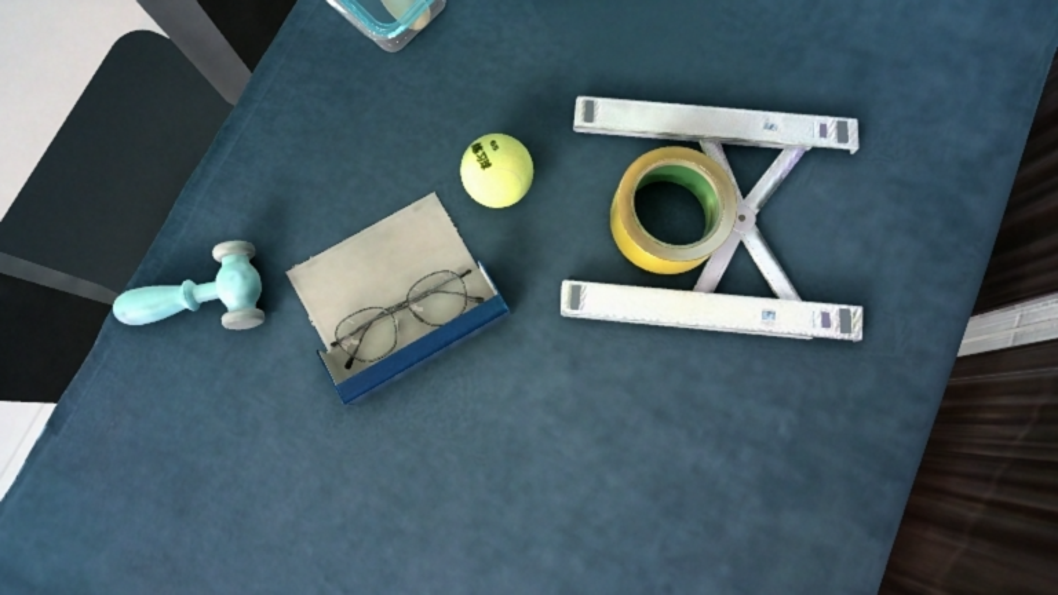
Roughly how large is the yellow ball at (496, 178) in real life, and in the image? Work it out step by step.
True size: about 6.5 cm
Edges: (496, 133), (496, 207)
Size in pixels = 207 - 133 = 74 px
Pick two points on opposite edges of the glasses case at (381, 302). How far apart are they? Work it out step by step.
True size: about 15.8 cm
Edges: (319, 338), (470, 252)
Size in pixels = sqrt((470 - 319)^2 + (338 - 252)^2) = 174 px
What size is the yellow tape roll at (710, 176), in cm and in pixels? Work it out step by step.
True size: about 11.5 cm
Edges: (625, 255), (717, 163)
Size in pixels = sqrt((717 - 625)^2 + (255 - 163)^2) = 130 px
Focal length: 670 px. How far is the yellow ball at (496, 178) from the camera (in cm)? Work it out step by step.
Depth = focal length * true size / size in pixels = 670 * 6.5 / 74 = 58.9 cm
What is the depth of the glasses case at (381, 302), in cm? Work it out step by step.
Depth = focal length * true size / size in pixels = 670 * 15.8 / 174 = 60.8 cm
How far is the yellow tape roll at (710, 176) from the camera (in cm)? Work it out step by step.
Depth = focal length * true size / size in pixels = 670 * 11.5 / 130 = 59.3 cm
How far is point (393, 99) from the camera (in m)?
0.653
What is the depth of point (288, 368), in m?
0.603
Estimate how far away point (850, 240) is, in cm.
63.4
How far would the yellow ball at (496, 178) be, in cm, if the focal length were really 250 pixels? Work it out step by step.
Depth = focal length * true size / size in pixels = 250 * 6.5 / 74 = 22.0 cm
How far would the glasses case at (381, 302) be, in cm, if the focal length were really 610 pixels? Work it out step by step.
Depth = focal length * true size / size in pixels = 610 * 15.8 / 174 = 55.4 cm
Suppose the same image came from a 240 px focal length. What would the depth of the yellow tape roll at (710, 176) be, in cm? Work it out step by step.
Depth = focal length * true size / size in pixels = 240 * 11.5 / 130 = 21.2 cm
